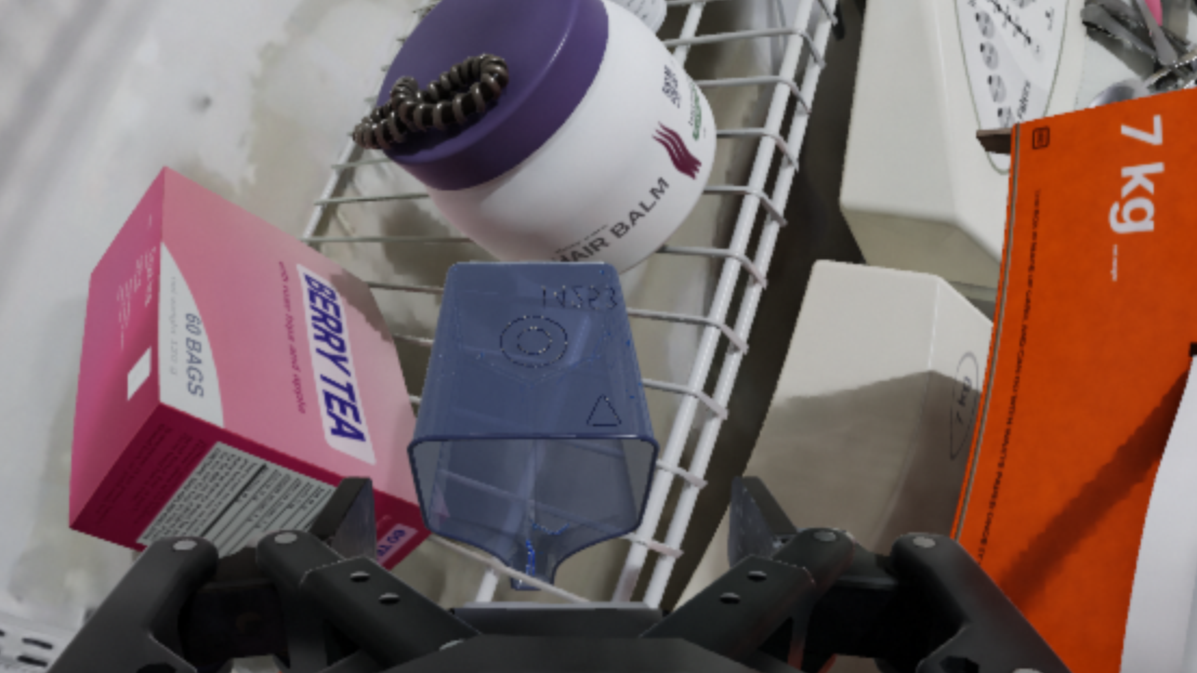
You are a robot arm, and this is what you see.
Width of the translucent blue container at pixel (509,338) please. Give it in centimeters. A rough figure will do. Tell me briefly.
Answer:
The width across the translucent blue container at pixel (509,338) works out to 6cm.
